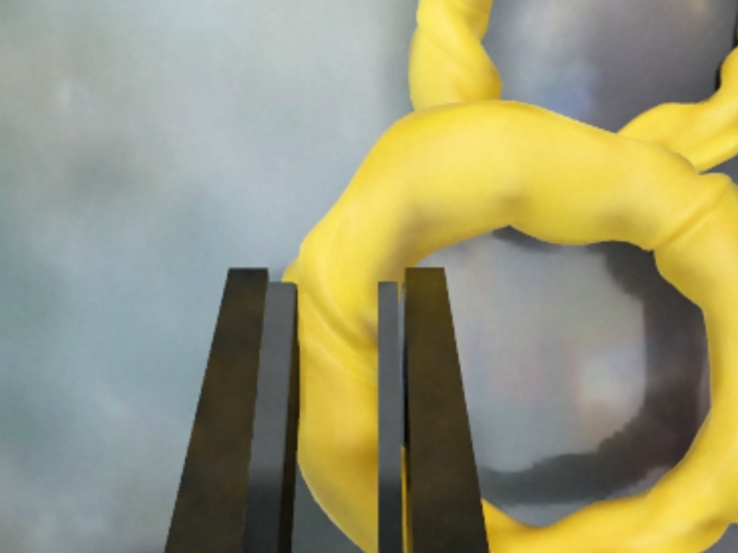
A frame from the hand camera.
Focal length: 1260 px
Comparing how far the dough ring seen at (527,188) and pixel (521,264) are from the camera, the nearer is the dough ring seen at (527,188).
Measured point to point, the dough ring seen at (527,188) and pixel (568,39) are 5 cm apart.
When pixel (433,135) and pixel (67,248) are compared by distance to the camera, the closer is pixel (433,135).
The camera sees pixel (95,65) at a depth of 18 cm.
The distance from the camera to pixel (572,298) is 18 cm.
The distance from the camera to pixel (27,85) comes out to 18 cm.
The range from the camera to pixel (568,39) is 18 cm.
